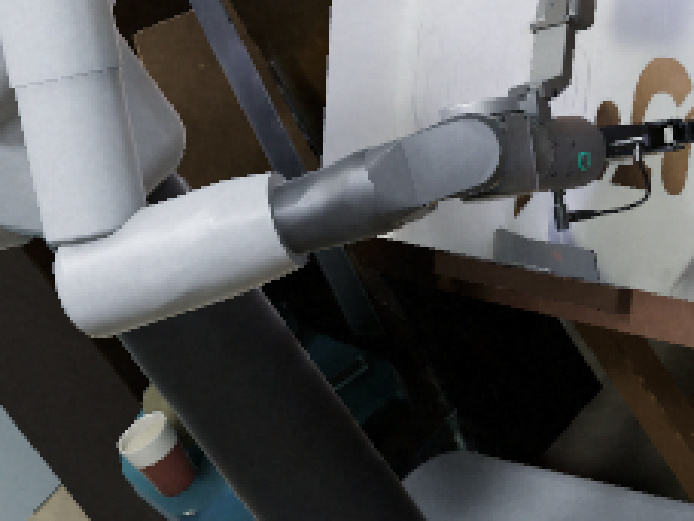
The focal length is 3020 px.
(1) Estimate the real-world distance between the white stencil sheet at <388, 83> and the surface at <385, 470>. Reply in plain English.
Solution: Somewhere around 0.49 meters.
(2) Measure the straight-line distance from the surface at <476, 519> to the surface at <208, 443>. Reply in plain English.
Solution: Somewhere around 0.39 meters.
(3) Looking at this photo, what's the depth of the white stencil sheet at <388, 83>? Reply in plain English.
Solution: Close to 3.11 meters.
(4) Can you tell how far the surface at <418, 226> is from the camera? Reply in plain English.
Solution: About 3.06 meters from the camera.
